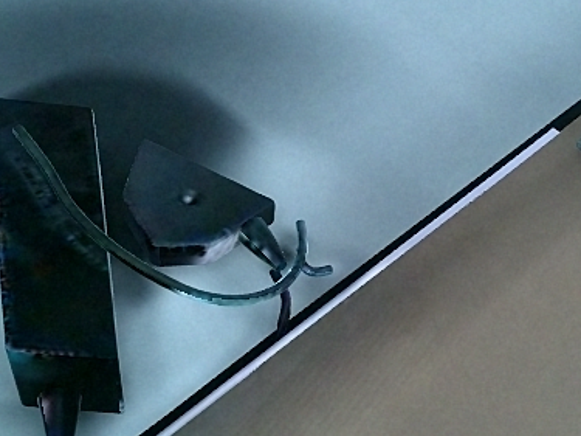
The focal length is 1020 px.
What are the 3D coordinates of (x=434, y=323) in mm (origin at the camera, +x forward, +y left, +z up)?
(613, -87, -64)

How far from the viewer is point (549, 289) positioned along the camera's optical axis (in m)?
0.638

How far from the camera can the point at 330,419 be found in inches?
22.44

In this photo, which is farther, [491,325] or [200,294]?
[491,325]

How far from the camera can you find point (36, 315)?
529 millimetres

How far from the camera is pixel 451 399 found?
1.916 ft

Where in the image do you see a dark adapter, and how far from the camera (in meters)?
(186,225), 0.617 meters

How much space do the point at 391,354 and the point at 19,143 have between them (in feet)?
0.819

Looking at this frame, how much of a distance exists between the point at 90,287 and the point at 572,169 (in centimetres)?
34.7

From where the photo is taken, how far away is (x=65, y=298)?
1.760ft

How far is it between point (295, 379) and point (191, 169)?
153 mm

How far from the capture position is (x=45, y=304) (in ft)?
1.750

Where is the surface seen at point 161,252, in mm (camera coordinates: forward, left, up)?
(610, 76, -20)

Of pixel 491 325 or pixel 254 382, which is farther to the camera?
pixel 491 325

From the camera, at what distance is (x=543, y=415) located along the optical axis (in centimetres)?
58.2

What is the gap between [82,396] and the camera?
54.7cm

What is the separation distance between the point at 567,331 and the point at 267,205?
7.94 inches

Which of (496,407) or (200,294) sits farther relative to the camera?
(496,407)
